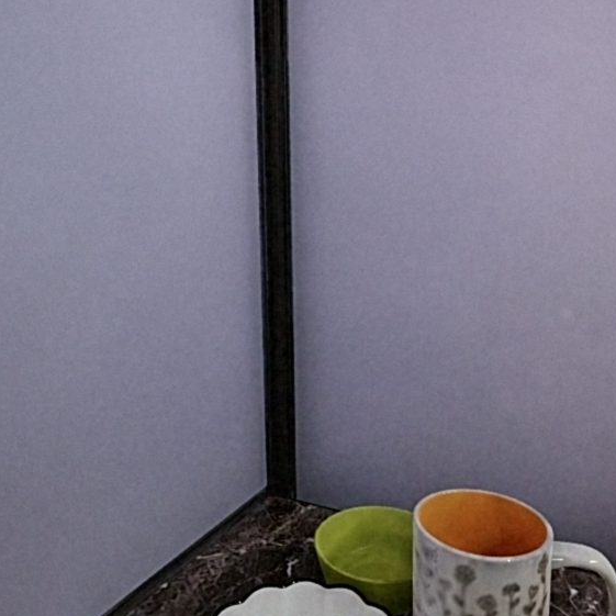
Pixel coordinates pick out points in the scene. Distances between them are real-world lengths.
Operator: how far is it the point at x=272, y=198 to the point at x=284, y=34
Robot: The straight-line distance between the point at x=272, y=198 and the point at x=284, y=34 is 7.9 inches.
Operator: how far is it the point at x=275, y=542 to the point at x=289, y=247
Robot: The straight-line distance between the point at x=275, y=542 and the point at x=289, y=247 is 13.8 inches.
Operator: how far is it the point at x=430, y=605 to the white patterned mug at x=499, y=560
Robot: The straight-line distance between the point at x=430, y=605 and the white patterned mug at x=499, y=560 is 2.4 inches.
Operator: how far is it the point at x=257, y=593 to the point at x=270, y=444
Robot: The straight-line distance between the point at x=257, y=593 and the point at x=270, y=444 is 11.7 inches.
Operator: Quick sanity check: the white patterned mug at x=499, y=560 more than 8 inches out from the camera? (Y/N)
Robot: Y.
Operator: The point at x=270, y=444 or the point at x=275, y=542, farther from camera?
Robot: In this photo, of the point at x=270, y=444 and the point at x=275, y=542, the more distant one is the point at x=270, y=444.
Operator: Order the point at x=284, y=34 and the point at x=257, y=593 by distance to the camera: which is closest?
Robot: The nearer to the camera, of the point at x=284, y=34 and the point at x=257, y=593, is the point at x=257, y=593.
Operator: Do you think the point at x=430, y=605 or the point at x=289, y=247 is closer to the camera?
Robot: Between the point at x=289, y=247 and the point at x=430, y=605, the nearer to the camera turns out to be the point at x=430, y=605.
